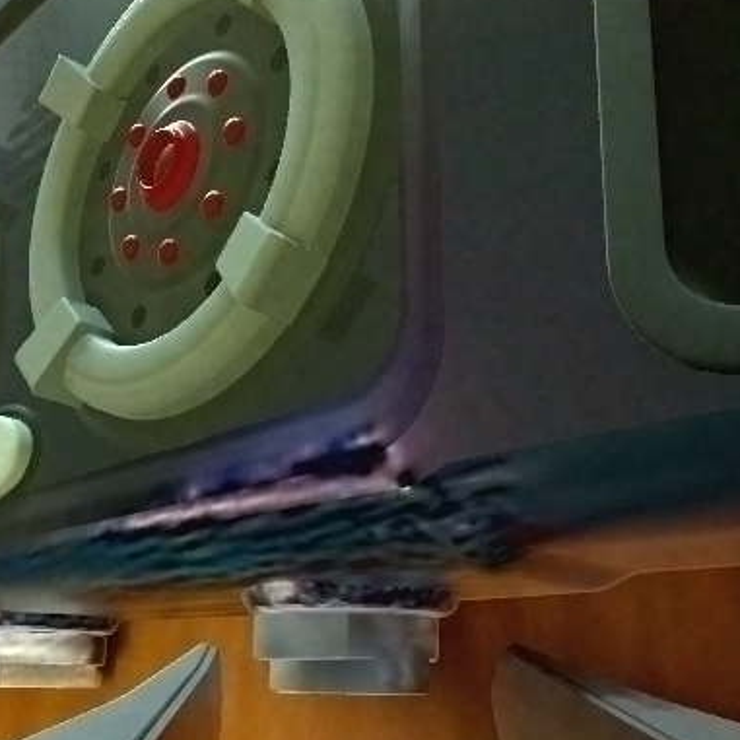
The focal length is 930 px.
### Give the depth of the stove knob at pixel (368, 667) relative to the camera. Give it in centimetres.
About 12.9 centimeters.

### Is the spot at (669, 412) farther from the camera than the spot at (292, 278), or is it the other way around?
The spot at (292, 278).

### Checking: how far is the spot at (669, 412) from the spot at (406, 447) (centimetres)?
About 3.2 centimeters.

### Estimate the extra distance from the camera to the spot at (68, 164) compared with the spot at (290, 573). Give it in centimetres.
About 4.9 centimeters.

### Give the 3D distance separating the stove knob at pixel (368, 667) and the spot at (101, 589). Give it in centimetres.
About 5.2 centimeters.

